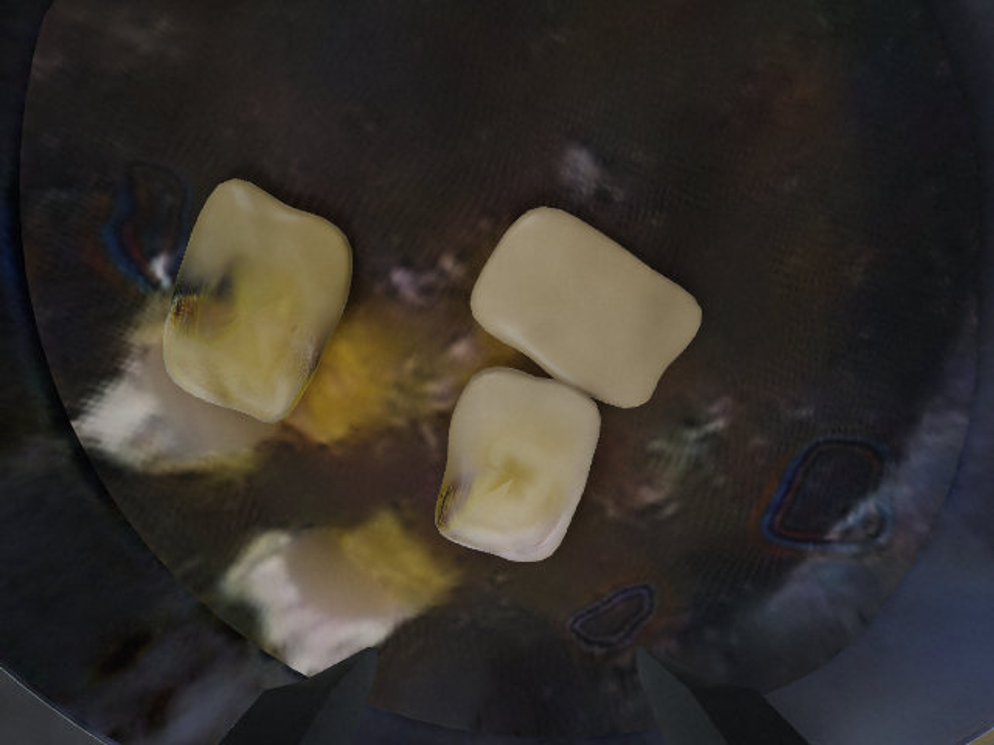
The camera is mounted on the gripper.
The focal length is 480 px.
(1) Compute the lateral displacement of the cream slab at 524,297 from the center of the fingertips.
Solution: Right by 0.7 centimeters
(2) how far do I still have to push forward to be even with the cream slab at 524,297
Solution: Roughly 2.6 centimeters
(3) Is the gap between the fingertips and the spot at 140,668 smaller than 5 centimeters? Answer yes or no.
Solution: No
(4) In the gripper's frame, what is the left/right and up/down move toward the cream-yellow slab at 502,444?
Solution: Left by 0.1 centimeters; up by 5.1 centimeters
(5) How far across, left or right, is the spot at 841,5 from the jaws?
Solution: Right by 10.3 centimeters
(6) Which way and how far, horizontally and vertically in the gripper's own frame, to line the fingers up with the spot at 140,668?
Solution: Left by 11.9 centimeters; down by 2.1 centimeters
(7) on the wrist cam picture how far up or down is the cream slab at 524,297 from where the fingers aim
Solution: Up by 9.9 centimeters
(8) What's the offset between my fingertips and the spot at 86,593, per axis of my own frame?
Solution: Left by 13.4 centimeters; up by 0.4 centimeters; forward by 3.2 centimeters
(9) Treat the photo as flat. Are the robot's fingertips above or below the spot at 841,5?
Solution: Below
